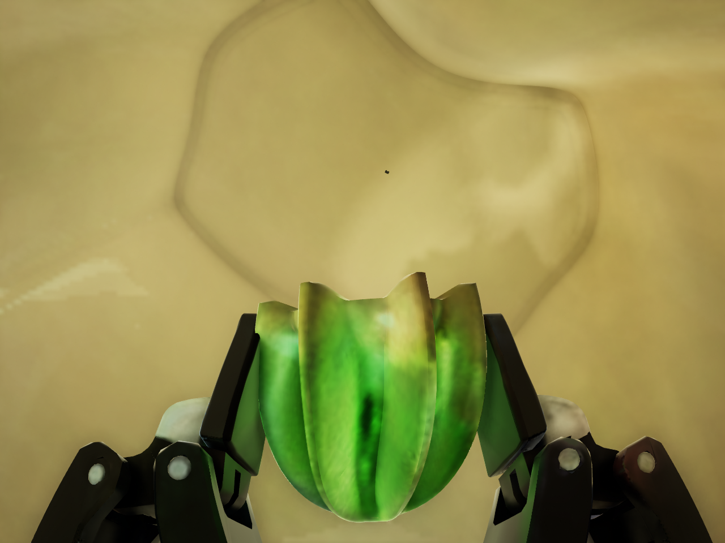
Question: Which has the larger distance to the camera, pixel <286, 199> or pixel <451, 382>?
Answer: pixel <286, 199>

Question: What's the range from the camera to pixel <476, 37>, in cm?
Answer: 6.9

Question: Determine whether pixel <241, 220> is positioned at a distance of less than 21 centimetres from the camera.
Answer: Yes.

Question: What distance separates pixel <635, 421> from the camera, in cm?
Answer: 7.5

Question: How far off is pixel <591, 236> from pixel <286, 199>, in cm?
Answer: 14.3

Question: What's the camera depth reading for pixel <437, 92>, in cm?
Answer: 11.5

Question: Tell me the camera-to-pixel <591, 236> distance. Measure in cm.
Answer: 12.6

